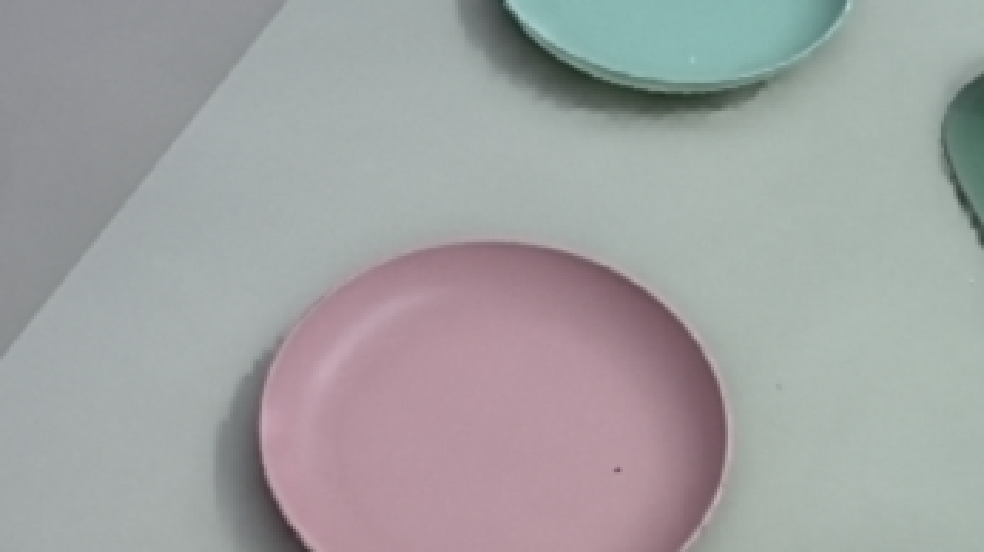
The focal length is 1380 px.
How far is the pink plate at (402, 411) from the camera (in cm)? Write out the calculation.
Physical size: about 19.1 cm
Edges: (259, 433), (730, 433)
Apparent size = 730 - 259 = 471 px
Distance from the camera = focal length * physical size / apparent size = 1380 * 19.1 / 471 = 56.0 cm
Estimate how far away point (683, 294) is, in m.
0.626
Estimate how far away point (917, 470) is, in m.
0.576
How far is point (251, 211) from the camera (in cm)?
64.9
